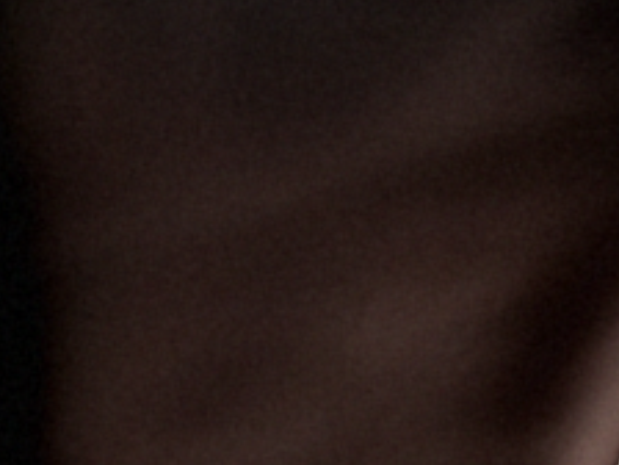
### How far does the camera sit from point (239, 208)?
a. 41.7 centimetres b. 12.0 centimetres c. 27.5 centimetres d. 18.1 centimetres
b

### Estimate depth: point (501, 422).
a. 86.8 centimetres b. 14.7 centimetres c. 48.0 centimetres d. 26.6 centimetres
b

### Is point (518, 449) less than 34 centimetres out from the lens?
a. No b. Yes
b

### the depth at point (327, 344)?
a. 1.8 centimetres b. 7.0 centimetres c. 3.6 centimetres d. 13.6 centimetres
d

